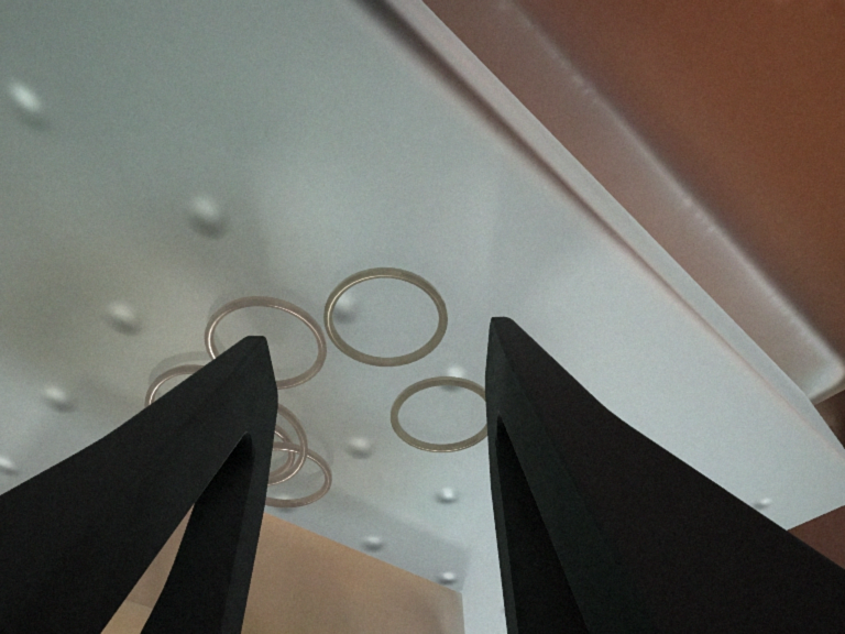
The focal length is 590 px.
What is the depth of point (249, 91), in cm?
7.5
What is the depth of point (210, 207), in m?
0.085
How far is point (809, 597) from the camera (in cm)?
3.4
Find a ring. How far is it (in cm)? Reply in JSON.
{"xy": [430, 345], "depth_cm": 9.8}
